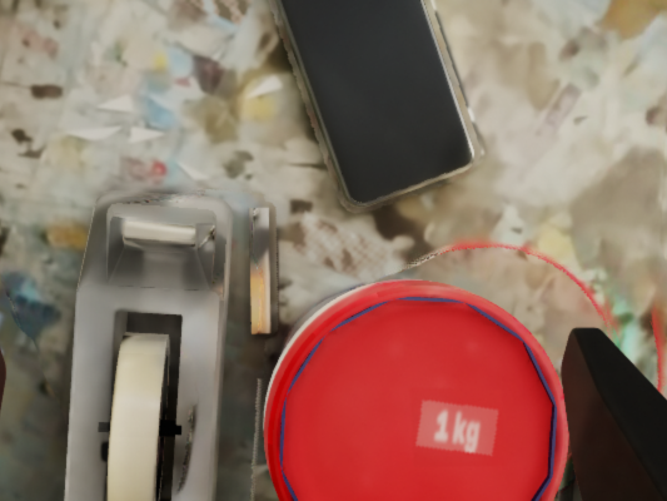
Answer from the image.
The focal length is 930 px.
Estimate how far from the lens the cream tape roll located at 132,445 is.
approx. 38.6 centimeters
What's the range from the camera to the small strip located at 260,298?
approx. 49.5 centimeters
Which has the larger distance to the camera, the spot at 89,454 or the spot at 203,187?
the spot at 203,187
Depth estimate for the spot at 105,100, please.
approx. 48.7 centimeters
